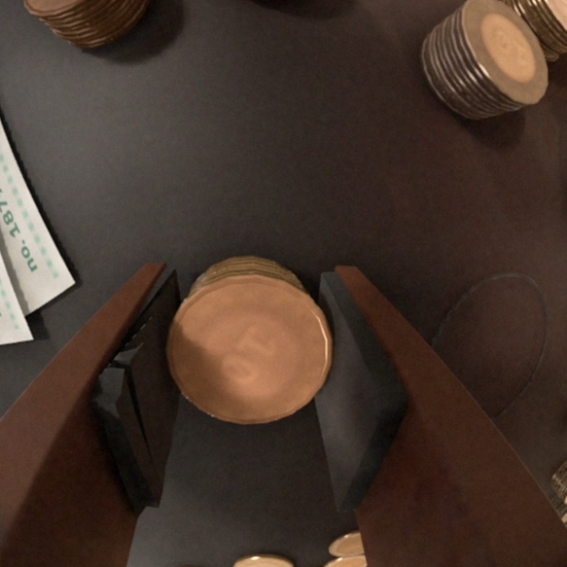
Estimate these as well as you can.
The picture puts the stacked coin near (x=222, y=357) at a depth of 4.8 cm.
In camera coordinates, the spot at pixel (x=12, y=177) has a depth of 6.1 cm.
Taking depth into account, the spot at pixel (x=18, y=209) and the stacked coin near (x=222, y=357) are 6.9 cm apart.
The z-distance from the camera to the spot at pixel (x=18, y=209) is 6.3 cm.
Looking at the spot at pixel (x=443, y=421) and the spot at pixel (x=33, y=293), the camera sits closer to the spot at pixel (x=443, y=421).
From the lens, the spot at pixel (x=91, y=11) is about 4.2 cm away.
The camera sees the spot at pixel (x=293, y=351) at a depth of 4.9 cm.
